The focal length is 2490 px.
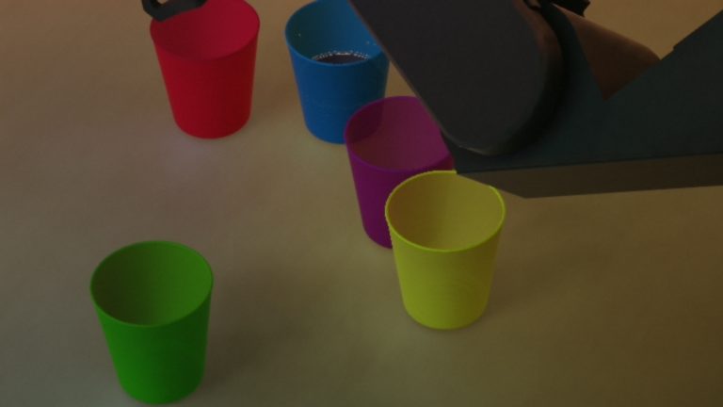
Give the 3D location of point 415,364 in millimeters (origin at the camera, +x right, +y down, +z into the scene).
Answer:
(35, 103, 1600)

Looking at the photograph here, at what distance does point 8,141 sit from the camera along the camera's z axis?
69.77 inches

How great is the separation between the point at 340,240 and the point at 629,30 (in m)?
0.309

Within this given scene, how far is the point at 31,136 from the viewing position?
5.828 feet

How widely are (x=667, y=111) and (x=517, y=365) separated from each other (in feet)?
1.218

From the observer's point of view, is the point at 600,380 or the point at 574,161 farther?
the point at 600,380

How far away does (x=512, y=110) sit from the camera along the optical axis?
4.281 feet

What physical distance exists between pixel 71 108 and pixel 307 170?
0.610 feet

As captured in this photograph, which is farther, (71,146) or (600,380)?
(71,146)

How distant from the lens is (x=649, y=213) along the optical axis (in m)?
1.701

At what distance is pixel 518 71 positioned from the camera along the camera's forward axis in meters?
1.308

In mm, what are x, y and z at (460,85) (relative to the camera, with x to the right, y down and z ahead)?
(53, -63, 1334)

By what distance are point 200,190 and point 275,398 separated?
8.13 inches

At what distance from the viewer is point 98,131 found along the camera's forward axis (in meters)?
1.778

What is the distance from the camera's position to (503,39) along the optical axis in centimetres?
132.0

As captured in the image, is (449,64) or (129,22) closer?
(449,64)

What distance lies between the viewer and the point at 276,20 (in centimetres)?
186.9

